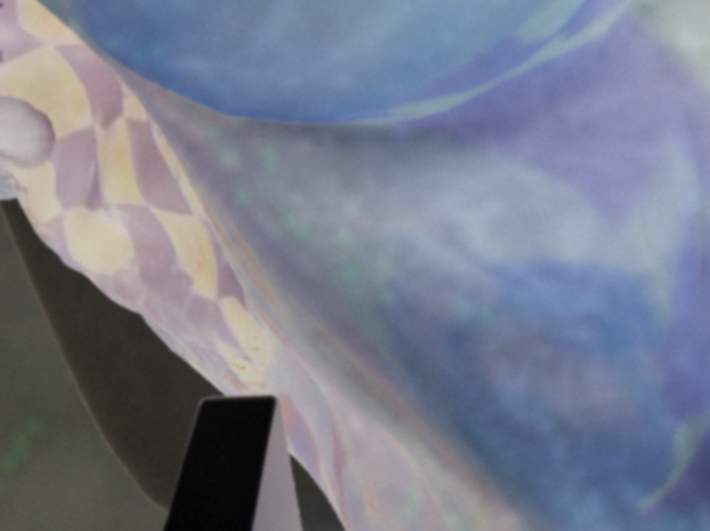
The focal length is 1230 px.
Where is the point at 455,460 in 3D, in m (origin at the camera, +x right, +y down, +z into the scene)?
(0.010, 0.019, 0.121)

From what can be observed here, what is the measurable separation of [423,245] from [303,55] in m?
0.03

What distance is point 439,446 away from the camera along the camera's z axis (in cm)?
12.2

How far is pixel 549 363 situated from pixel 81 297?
1.008ft

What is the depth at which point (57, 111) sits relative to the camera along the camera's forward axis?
21.9 cm

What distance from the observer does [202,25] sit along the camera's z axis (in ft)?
0.23

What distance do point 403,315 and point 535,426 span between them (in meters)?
0.01

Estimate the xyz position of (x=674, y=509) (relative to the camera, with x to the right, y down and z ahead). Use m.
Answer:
(0.030, 0.023, 0.115)

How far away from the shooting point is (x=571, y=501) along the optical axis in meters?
0.11

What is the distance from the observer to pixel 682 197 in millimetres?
96

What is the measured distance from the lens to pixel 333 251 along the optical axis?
0.10 m

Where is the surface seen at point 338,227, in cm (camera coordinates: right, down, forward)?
(-0.1, -0.3, 9.7)

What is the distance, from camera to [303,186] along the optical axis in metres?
0.10

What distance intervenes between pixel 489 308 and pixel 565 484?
2.2 cm

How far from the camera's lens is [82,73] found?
208 millimetres

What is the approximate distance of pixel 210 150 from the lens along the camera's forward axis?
10.1cm
